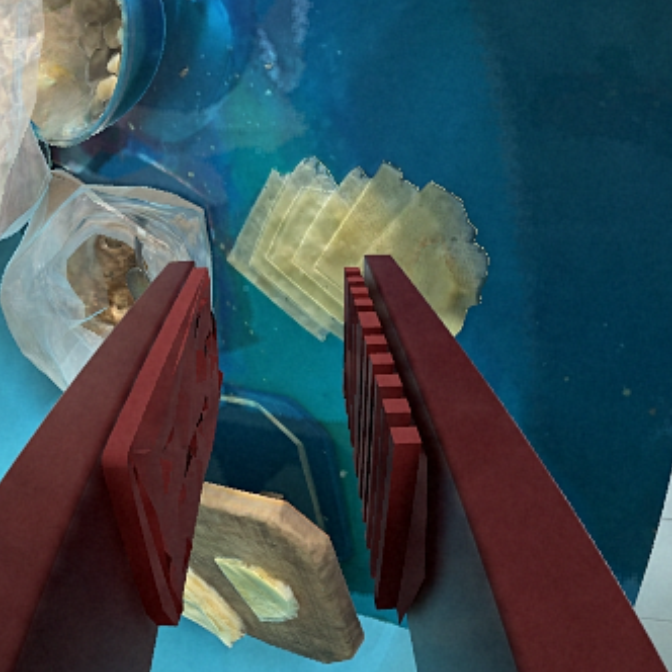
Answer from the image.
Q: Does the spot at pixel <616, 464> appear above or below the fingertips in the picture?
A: The spot at pixel <616, 464> appears below the fingertips in the picture.
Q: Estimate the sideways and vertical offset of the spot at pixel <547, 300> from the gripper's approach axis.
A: It's 4.5 inches right and 1.8 inches down in the gripper's frame.
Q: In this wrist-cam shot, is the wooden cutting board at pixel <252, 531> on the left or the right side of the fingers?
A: Left.
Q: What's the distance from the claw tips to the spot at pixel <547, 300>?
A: The spot at pixel <547, 300> is 7.2 inches away.
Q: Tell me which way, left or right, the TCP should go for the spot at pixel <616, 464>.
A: Right, no doubt.
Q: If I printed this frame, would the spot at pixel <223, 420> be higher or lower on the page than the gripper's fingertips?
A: In the frame, the spot at pixel <223, 420> appears lower than the gripper's fingertips.
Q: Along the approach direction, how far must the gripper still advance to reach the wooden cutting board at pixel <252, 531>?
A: 7.0 inches along the approach axis.
